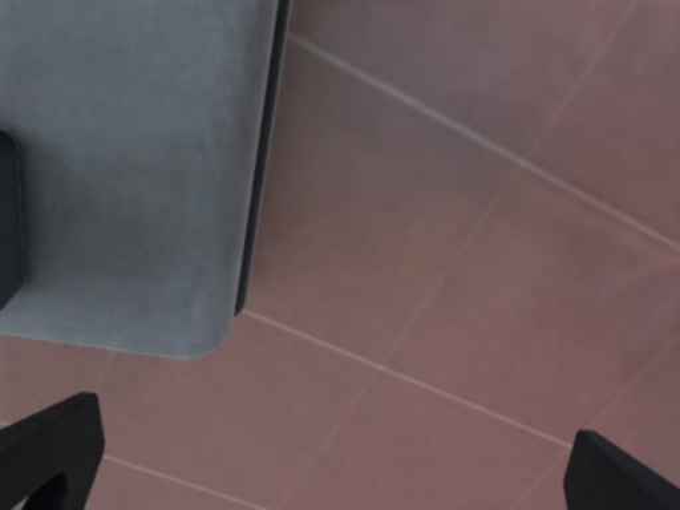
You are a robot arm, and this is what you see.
Prompt: By how much, and which way, is the surface at <24, 175> off to the side of the gripper? Reply in plain English.
Response: That's 23.9 cm to the left.

Prompt: Does the surface at <79, 57> appear on the left or right relative to the tool tip? Reply in plain English.
Response: left

Prompt: What's the offset between my fingertips and the surface at <110, 100>, per axis of my own frame? Reply in plain English.
Response: 16.8 cm to the left, 0.0 cm up and 31.0 cm forward from the fingertips.

Prompt: Forward gap along the gripper's pointing direction between gripper tips and the surface at <24, 175>? Reply in plain English.
Response: 30.8 cm.

